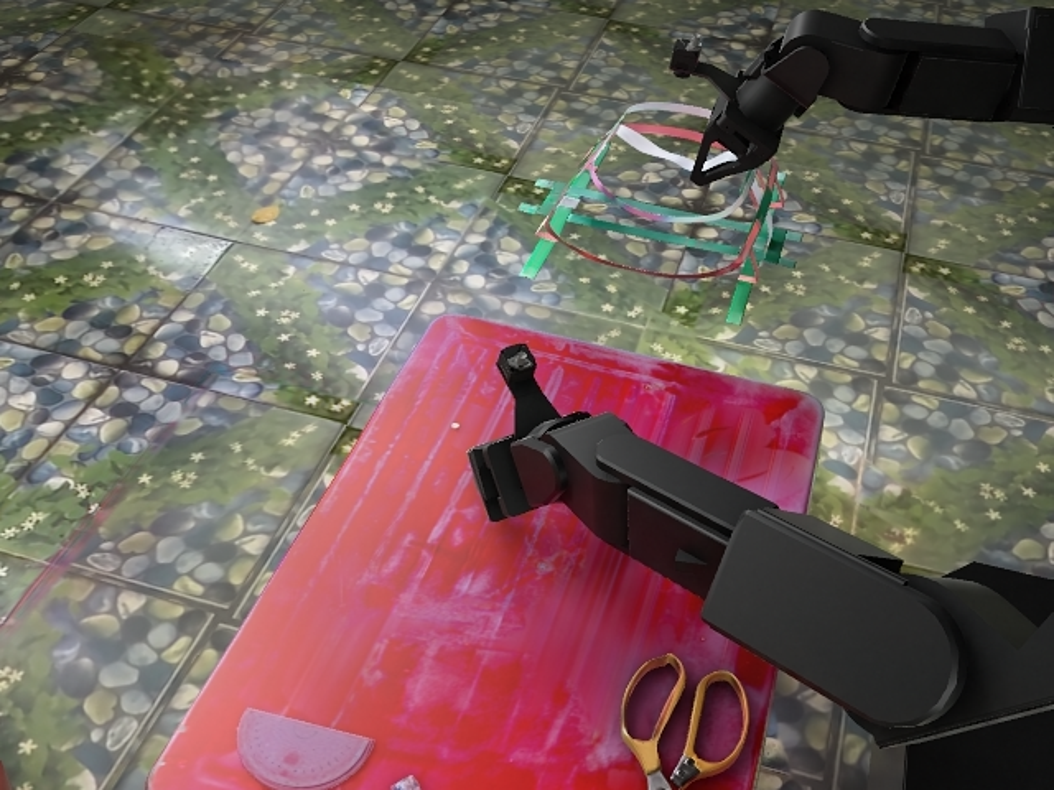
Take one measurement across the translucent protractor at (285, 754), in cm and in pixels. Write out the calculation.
Physical span ≈ 9.3 cm
Endpoints: (237, 742), (353, 771)
Span in pixels = sqrt((353 - 237)^2 + (771 - 742)^2) = 120 px
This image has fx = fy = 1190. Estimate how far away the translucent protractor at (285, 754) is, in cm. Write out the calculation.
Depth = focal length * physical span / span in pixels = 1190 * 9.3 / 120 = 92.2 cm
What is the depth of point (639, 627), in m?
0.996
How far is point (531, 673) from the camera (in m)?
0.959
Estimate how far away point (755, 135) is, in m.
1.155
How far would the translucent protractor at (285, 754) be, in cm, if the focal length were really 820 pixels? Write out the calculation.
Depth = focal length * physical span / span in pixels = 820 * 9.3 / 120 = 63.6 cm
